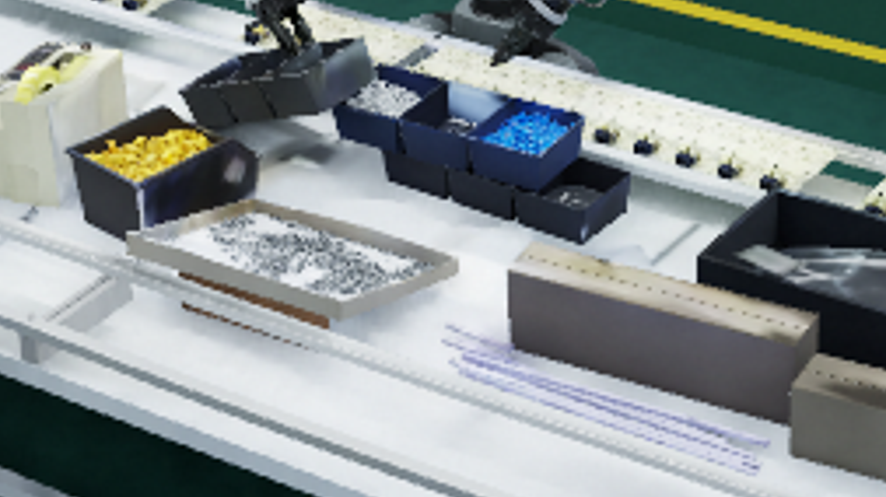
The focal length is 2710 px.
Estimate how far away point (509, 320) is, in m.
3.428
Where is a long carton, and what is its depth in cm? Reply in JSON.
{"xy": [733, 348], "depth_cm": 324.9}
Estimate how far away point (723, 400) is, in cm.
330.1
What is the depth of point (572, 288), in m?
3.341
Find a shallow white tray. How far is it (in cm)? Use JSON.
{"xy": [194, 267], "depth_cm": 349.8}
